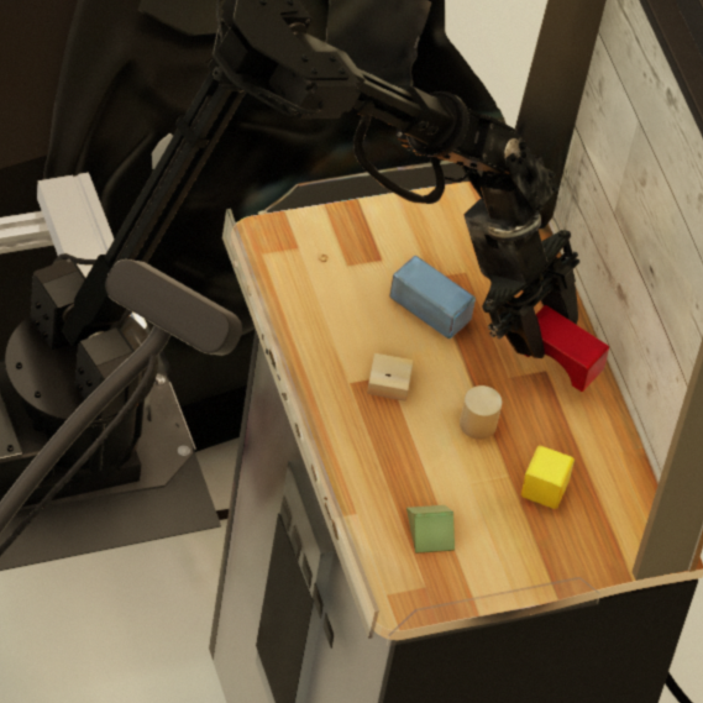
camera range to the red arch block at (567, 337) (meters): 2.69
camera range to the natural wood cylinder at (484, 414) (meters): 2.67
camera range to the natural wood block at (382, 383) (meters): 2.70
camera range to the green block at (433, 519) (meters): 2.62
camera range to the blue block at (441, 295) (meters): 2.73
